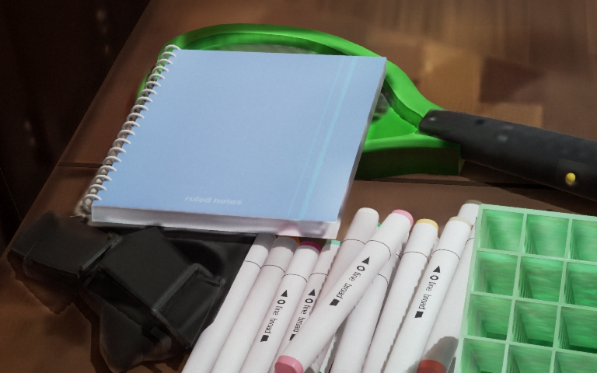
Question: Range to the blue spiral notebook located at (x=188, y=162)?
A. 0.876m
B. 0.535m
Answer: A.

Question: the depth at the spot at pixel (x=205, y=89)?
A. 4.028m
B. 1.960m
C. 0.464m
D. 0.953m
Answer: D.

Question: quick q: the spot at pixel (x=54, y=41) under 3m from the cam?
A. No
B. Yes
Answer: B.

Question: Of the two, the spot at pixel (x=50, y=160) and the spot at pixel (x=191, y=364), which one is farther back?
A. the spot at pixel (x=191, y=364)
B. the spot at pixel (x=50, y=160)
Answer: B.

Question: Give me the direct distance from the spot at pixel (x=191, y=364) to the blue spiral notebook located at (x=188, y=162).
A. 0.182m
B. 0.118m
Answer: A.

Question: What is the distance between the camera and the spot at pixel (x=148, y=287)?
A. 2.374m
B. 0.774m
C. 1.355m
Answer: B.

